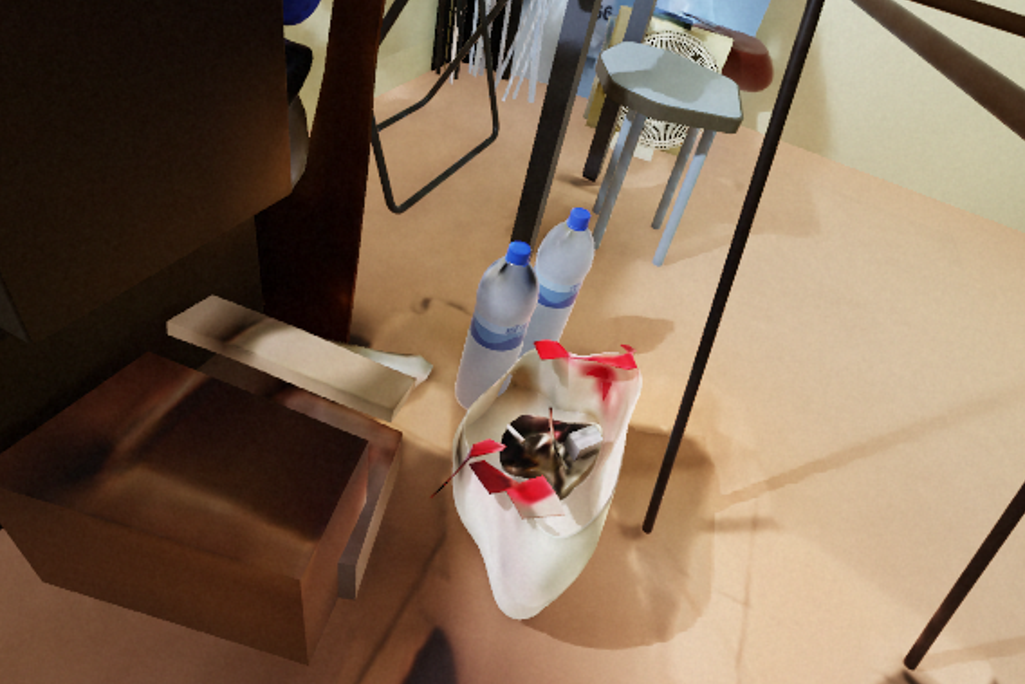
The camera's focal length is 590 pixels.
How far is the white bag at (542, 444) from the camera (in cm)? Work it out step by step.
Actual size ~ 30.1 cm
Edge pixels: (490, 581), (577, 355)
Size in pixels = sqrt((577 - 490)**2 + (581 - 355)**2) = 242 px
Distance from the camera = focal length * actual size / size in pixels = 590 * 30.1 / 242 = 73.4 cm
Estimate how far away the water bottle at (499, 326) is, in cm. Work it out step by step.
Actual size ~ 8.0 cm
Edge pixels: (471, 317), (524, 335)
Size in pixels = sqrt((524 - 471)**2 + (335 - 317)**2) = 56 px
Distance from the camera = focal length * actual size / size in pixels = 590 * 8.0 / 56 = 84.3 cm
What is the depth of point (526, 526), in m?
0.627
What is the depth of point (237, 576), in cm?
53.3
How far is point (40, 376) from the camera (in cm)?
57.6
